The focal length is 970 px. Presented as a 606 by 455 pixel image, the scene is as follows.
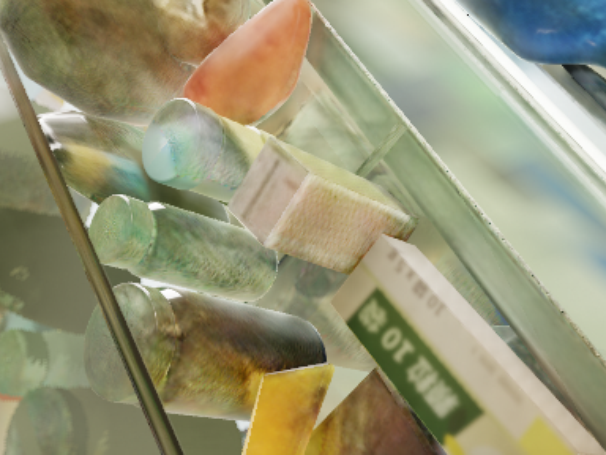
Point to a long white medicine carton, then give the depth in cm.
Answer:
(425,364), 43.1 cm

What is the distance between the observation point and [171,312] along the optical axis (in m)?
0.436

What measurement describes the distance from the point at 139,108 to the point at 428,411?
29.8cm

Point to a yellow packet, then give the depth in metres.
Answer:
(286, 421), 0.451 metres

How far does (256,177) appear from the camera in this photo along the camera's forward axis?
452 mm

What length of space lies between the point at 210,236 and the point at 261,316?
5.5 centimetres

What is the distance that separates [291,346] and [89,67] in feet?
0.729

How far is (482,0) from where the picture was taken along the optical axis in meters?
1.042

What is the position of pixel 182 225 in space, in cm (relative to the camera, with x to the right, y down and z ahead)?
(-6.1, -0.1, 49.5)

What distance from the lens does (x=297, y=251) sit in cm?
45.1

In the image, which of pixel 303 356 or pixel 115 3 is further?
pixel 115 3

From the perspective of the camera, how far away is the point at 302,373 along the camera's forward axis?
47.0 centimetres

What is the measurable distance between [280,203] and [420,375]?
0.099m

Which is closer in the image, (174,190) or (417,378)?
(417,378)

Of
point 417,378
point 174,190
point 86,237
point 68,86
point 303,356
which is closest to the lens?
point 86,237

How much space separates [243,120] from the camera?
0.572 m

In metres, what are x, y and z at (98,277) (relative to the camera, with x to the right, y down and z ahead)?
(-0.044, 0.011, 0.209)

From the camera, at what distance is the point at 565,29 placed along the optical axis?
40.54 inches

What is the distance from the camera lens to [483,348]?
1.355 feet

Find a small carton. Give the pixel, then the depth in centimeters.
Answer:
(321,206), 44.4 centimeters

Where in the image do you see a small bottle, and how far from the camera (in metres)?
(188, 237), 0.496 metres
